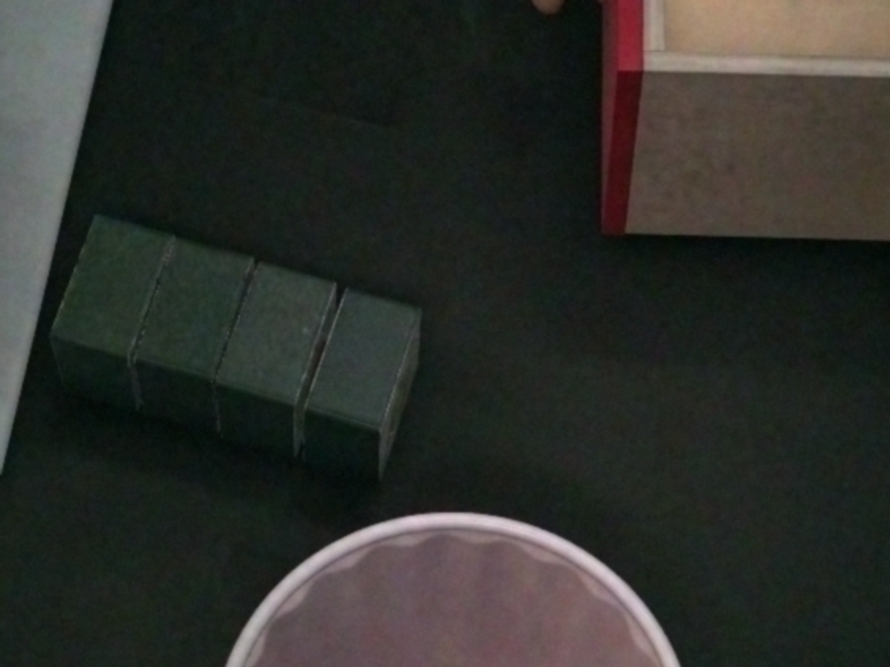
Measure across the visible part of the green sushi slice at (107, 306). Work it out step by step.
Real size ≈ 4.9 cm
Edge pixels: (90, 397), (125, 220)
Size in the image = sqrt((125 - 90)^2 + (397 - 220)^2) = 180 px
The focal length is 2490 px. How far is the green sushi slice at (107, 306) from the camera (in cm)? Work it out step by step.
Depth = focal length * real size / size in the image = 2490 * 4.9 / 180 = 67.8 cm
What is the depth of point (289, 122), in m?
0.698
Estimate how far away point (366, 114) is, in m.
0.701
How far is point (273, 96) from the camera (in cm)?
70.1
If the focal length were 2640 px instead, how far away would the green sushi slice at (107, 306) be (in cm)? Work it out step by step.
Depth = focal length * real size / size in the image = 2640 * 4.9 / 180 = 71.9 cm
